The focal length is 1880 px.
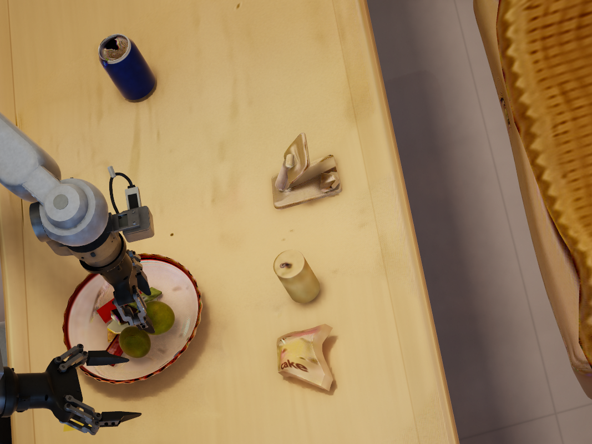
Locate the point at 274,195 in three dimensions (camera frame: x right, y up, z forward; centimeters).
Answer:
(-3.5, 4.2, 301.1)

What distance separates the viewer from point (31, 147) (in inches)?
104.29

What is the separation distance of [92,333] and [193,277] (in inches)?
7.33

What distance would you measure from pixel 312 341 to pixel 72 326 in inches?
15.96

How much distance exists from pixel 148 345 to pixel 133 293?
134 mm

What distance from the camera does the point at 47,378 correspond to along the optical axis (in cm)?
257.6

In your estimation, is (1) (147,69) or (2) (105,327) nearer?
(2) (105,327)

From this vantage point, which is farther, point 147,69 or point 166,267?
point 147,69

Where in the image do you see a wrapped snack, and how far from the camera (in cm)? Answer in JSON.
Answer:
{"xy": [307, 362], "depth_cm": 279.6}

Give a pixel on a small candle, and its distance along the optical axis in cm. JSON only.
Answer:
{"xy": [294, 265], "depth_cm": 284.2}

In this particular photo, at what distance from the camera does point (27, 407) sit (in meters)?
2.563

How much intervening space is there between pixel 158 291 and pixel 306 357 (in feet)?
0.981

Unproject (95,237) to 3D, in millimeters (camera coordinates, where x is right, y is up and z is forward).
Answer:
(-283, -22, 2649)

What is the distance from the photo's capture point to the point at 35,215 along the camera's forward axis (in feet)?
8.656

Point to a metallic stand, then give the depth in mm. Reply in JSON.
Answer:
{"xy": [309, 178], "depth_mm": 3007}

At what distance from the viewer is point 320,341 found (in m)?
2.819

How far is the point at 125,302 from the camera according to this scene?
9.123ft

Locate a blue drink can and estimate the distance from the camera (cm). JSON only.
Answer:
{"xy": [127, 72], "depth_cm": 314.3}

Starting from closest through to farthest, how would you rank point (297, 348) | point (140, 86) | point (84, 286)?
point (297, 348) → point (84, 286) → point (140, 86)

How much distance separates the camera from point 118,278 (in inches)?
108.96

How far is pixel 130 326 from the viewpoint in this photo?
9.617 feet

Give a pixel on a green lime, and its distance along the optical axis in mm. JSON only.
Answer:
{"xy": [133, 341], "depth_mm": 2876}
